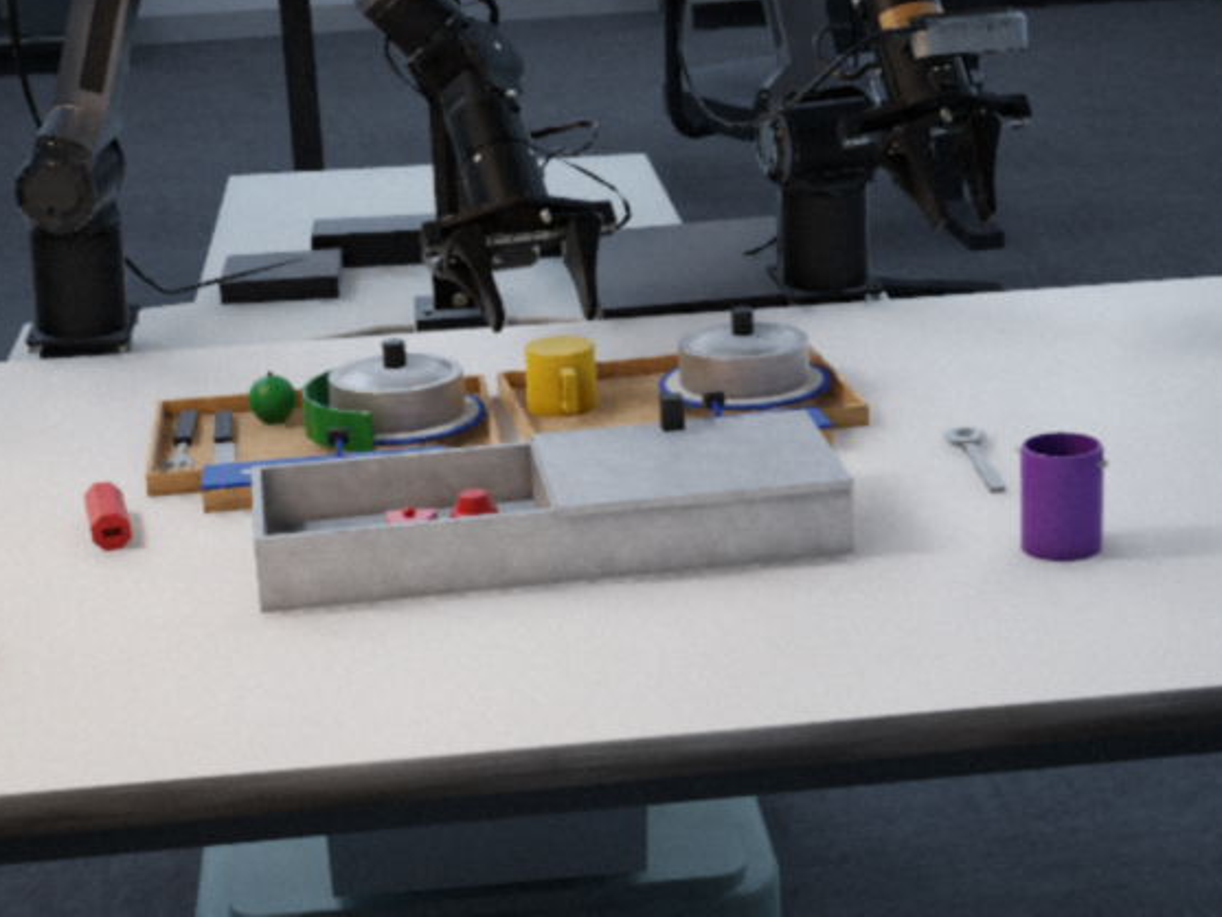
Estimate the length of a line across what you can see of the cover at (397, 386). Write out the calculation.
Real size ~ 9.3 cm
Edge pixels: (329, 386), (464, 386)
Size in pixels = 464 - 329 = 135 px
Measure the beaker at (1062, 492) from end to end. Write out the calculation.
Real size ~ 8.1 cm
Edge pixels: (1062, 432), (1062, 561)
Size in pixels = 561 - 432 = 129 px
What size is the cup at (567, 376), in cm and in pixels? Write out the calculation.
Real size ~ 4.9 cm
Edge pixels: (526, 376), (596, 376)
Size in pixels = 596 - 526 = 70 px
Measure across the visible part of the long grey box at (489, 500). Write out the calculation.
Real size ~ 37.8 cm
Edge pixels: (252, 524), (843, 465)
Size in pixels = sqrt((843 - 252)**2 + (524 - 465)**2) = 594 px
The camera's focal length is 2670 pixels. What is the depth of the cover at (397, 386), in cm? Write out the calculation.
Depth = focal length * real size / size in pixels = 2670 * 9.3 / 135 = 183.9 cm
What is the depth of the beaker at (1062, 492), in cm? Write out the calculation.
Depth = focal length * real size / size in pixels = 2670 * 8.1 / 129 = 167.7 cm
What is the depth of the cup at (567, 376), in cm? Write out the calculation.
Depth = focal length * real size / size in pixels = 2670 * 4.9 / 70 = 186.9 cm
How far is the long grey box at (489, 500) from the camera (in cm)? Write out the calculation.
Depth = focal length * real size / size in pixels = 2670 * 37.8 / 594 = 169.9 cm
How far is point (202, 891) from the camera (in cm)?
261.1
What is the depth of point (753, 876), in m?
2.611
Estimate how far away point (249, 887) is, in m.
2.572
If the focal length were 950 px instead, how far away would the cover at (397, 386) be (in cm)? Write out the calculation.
Depth = focal length * real size / size in pixels = 950 * 9.3 / 135 = 65.4 cm
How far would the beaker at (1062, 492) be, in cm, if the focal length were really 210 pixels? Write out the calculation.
Depth = focal length * real size / size in pixels = 210 * 8.1 / 129 = 13.2 cm
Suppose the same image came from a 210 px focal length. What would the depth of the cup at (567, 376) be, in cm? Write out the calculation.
Depth = focal length * real size / size in pixels = 210 * 4.9 / 70 = 14.7 cm
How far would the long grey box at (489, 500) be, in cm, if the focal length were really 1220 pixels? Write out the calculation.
Depth = focal length * real size / size in pixels = 1220 * 37.8 / 594 = 77.6 cm
